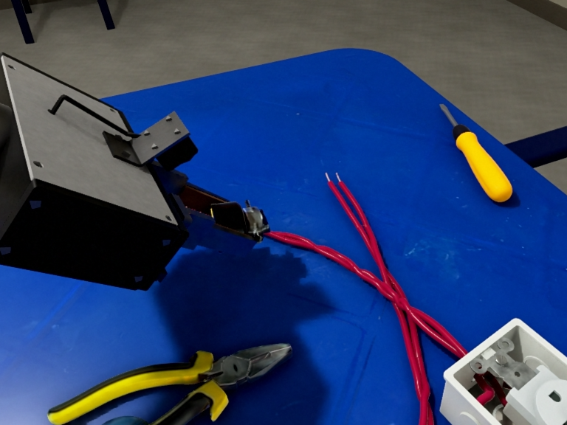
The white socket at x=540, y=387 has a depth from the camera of 26.9 cm.
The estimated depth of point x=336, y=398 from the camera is 32.4 cm.
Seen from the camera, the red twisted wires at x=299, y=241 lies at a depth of 41.8 cm.
